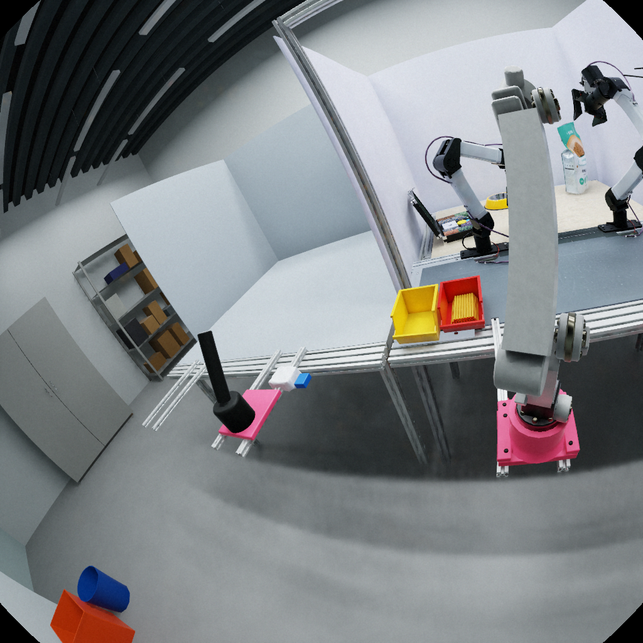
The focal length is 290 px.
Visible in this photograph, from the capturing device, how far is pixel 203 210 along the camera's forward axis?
1771mm

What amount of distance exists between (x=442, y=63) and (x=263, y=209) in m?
1.635

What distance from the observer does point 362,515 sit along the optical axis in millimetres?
1111

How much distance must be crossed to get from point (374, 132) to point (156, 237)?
4.223 ft

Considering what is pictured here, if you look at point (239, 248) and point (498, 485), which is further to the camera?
point (239, 248)

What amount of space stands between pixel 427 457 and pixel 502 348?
4.077 feet

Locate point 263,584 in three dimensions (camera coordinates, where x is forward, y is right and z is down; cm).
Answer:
(94.9, -26.6, 120.2)

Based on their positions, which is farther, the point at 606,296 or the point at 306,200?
the point at 306,200

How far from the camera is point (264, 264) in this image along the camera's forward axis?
223.4 cm

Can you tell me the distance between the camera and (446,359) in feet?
2.256

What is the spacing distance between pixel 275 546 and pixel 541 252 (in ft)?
5.011

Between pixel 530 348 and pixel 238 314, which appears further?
pixel 238 314

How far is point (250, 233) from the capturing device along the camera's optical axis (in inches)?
84.39

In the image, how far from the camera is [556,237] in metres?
0.163

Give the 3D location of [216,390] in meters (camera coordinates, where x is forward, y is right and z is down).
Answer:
(0.699, -0.264, 0.174)

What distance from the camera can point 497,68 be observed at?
3.221 ft

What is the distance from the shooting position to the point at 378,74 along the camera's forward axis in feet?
4.177
